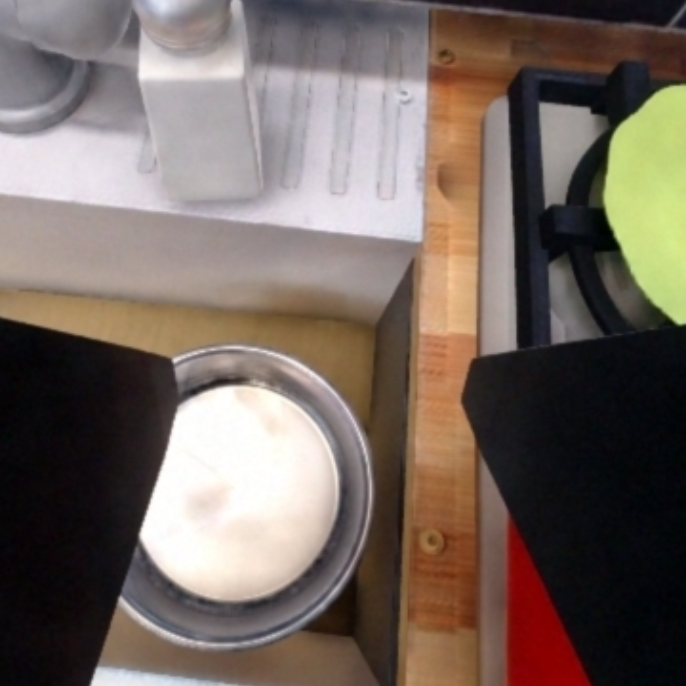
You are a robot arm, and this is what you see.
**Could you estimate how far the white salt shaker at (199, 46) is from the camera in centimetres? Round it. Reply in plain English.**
Somewhere near 13 centimeters.

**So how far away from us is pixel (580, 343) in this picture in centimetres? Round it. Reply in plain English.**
7 centimeters from the camera.

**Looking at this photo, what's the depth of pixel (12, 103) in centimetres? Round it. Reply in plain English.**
Roughly 17 centimeters.

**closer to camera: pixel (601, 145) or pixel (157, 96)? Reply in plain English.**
Pixel (157, 96) is closer.

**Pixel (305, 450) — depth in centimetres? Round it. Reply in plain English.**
I'd estimate 20 centimeters.

